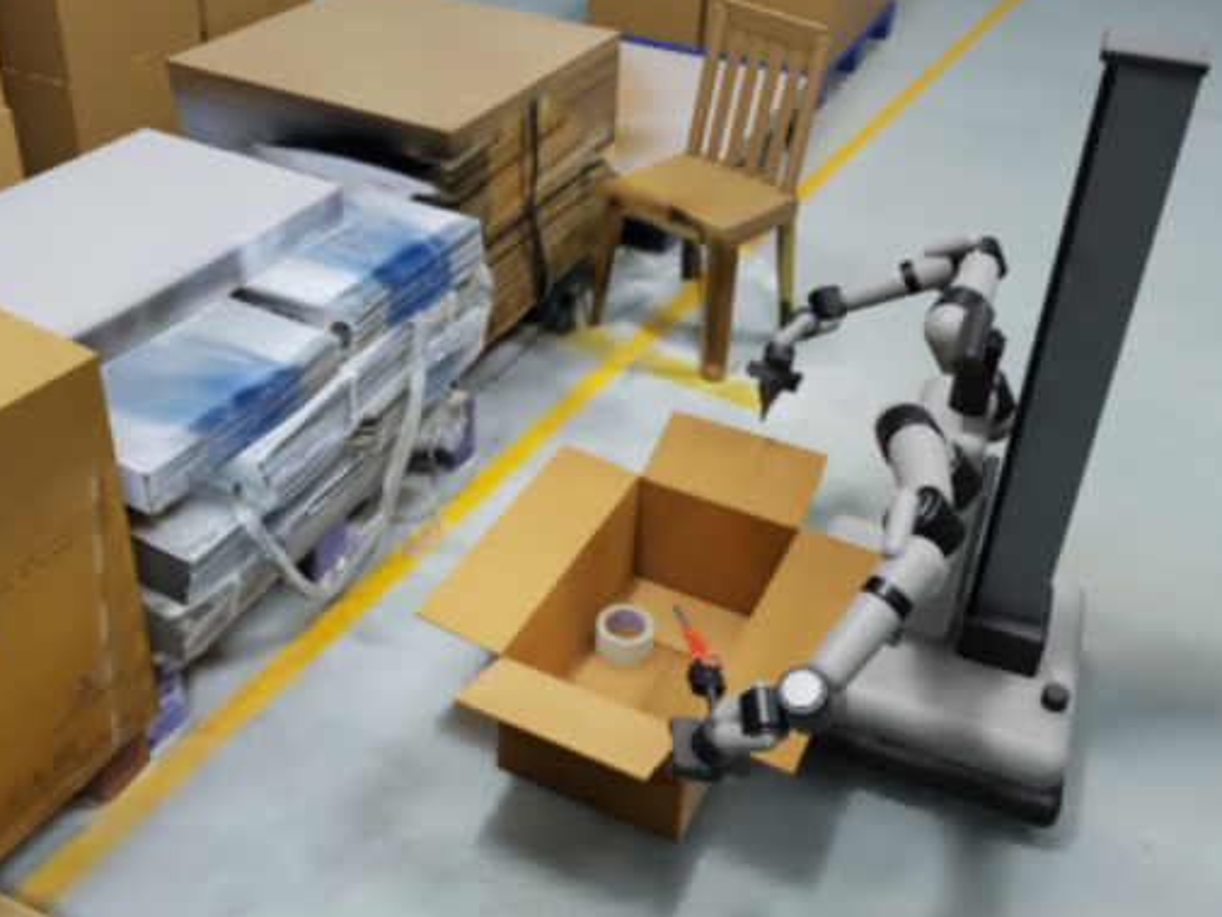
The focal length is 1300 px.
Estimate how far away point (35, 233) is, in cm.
232.9
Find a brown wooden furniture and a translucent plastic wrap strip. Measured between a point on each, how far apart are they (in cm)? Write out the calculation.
Brown wooden furniture: pixel (719, 221), depth ≈ 305.8 cm
Translucent plastic wrap strip: pixel (359, 550), depth ≈ 245.6 cm
Offset in the image plane ≈ 100.9 cm
Depth offset = 305.8 − 245.6 = 60.2 cm
Total distance = √(offset in the image plane² + depth offset²) = √(100.9² + 60.2²) = 117.5 cm
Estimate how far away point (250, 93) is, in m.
2.957
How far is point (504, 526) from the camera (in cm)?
228.5
